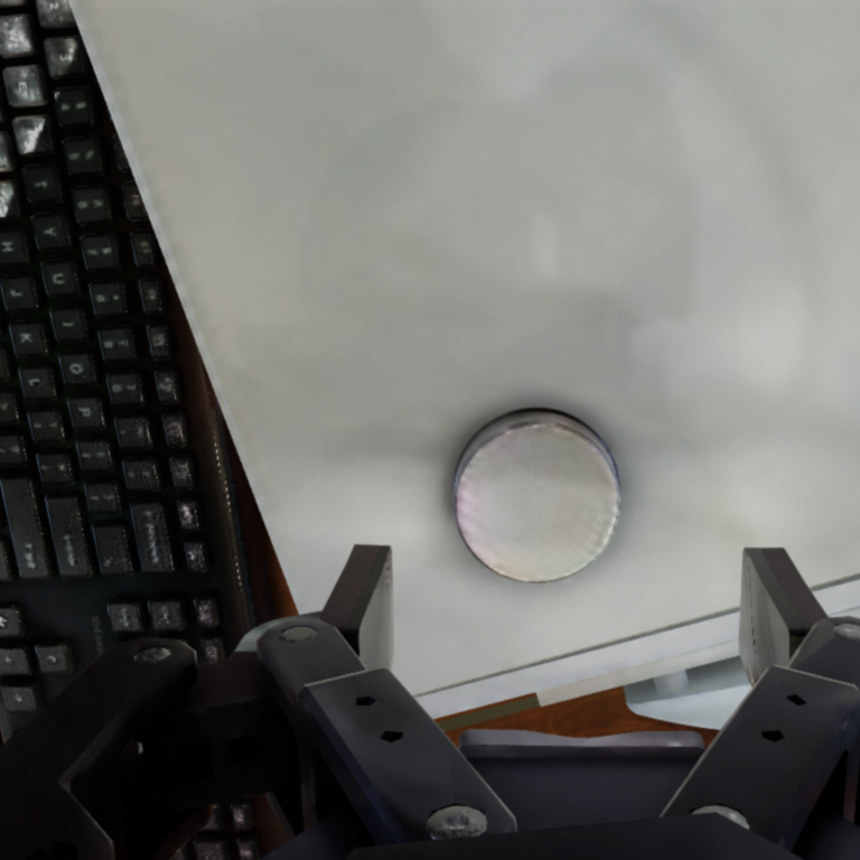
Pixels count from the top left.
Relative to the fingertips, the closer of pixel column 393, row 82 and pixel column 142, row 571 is pixel column 393, row 82.
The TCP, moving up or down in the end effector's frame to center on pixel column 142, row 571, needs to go 10 centimetres down.
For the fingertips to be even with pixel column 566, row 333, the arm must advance 7 centimetres.
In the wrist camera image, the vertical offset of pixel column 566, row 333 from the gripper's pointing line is 4 centimetres up.
